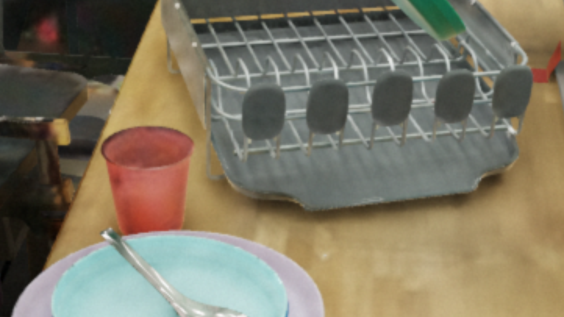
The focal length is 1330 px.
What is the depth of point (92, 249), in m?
1.141
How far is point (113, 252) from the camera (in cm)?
111.8
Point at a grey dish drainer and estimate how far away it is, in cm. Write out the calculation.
Position in the image: (294, 106)
Edge pixels: (186, 84), (532, 82)
Size in pixels = sqrt((532 - 186)^2 + (84 - 82)^2) = 346 px
Physical size ≈ 33.4 cm
Depth = focal length * physical size / size in pixels = 1330 * 33.4 / 346 = 128.4 cm
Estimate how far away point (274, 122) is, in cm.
119.5
